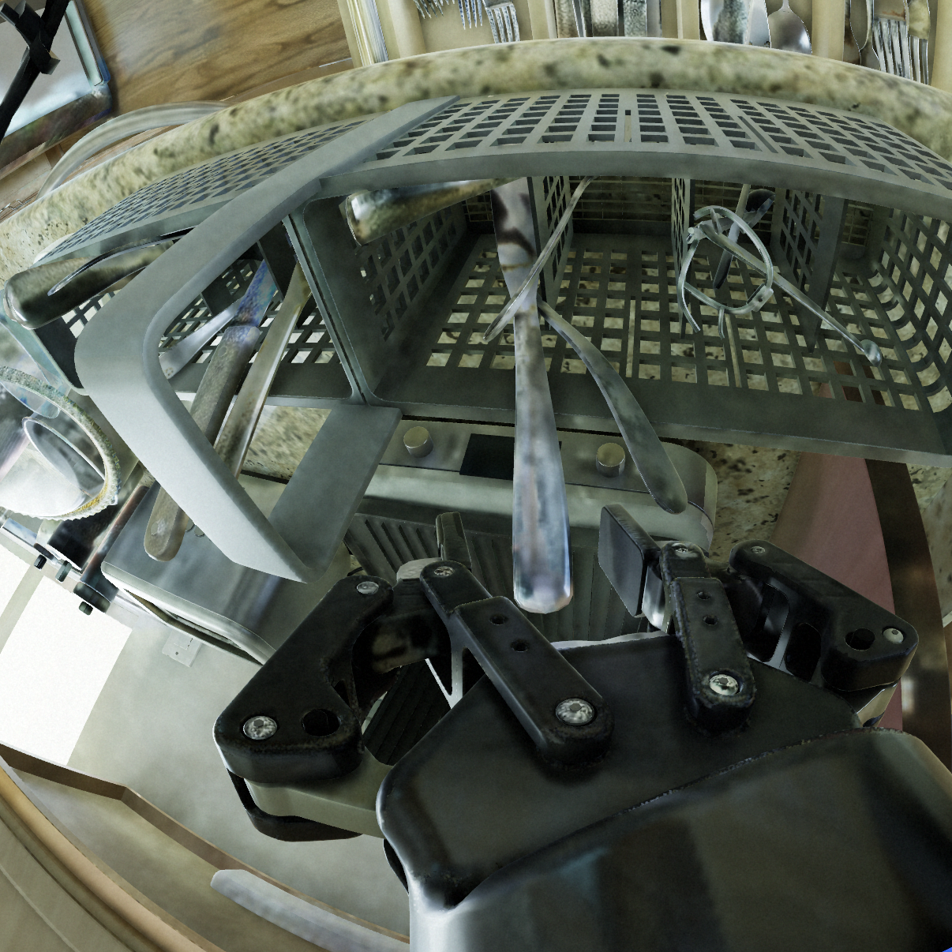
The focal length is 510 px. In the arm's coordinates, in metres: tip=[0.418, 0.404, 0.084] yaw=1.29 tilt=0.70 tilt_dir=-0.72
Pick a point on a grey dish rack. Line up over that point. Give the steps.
Grey dish rack: at (394, 323)
Where the gripper would land: (587, 266)
Offset right in the image ≈ -0.073 m
Offset up in the image ≈ 0.019 m (measured parallel to the ground, though from here the point appears below the landing spot)
Image right, in the arm's axes = (cos(yaw), sin(yaw)) = (cos(1.29), sin(1.29)) = (0.277, 0.961)
Image up, in the arm's axes = (-sin(yaw), cos(yaw)) = (-0.961, 0.277)
Move = offset right × image right + offset up × image up = -0.073 × (0.277, 0.961) + 0.019 × (-0.961, 0.277) = (-0.038, -0.065) m
New position = tip + move = (0.418, 0.404) + (-0.038, -0.065) = (0.380, 0.339) m
Length of the move = √((-0.038)² + (-0.065)²) = 0.075 m
Lined up before moving (within 0.02 m)? 0.075 ≥ 0.02, so no
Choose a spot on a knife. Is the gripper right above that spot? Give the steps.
Knife: at (211, 405)
Where the gripper would land: (587, 266)
Offset right in the image ≈ -0.144 m
Offset up in the image ≈ -0.004 m
Image right, in the arm's axes = (cos(yaw), sin(yaw)) = (cos(1.29), sin(1.29)) = (0.277, 0.961)
Image up, in the arm's axes = (-sin(yaw), cos(yaw)) = (-0.961, 0.277)
Move = offset right × image right + offset up × image up = -0.144 × (0.277, 0.961) + (-0.004) × (-0.961, 0.277) = (-0.036, -0.139) m
New position = tip + move = (0.418, 0.404) + (-0.036, -0.139) = (0.382, 0.265) m
Length of the move = √((-0.036)² + (-0.139)²) = 0.144 m
Lined up (within 0.02 m)? 0.144 ≥ 0.02, so no
